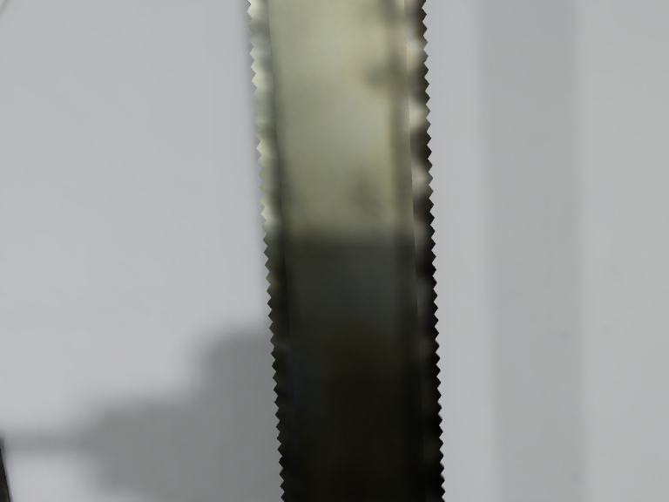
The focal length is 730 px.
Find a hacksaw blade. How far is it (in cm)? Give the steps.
Location: (361, 119)
Opposite edges: (264, 254), (432, 247)
Size in the image = √((432 − 264)² + (254 − 247)²) = 168 px
True size ≈ 1.8 cm
Depth = focal length × true size ÷ size in the image = 730 × 1.8 ÷ 168 = 7.8 cm
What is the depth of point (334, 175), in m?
0.079
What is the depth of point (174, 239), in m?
0.149
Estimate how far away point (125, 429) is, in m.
0.156
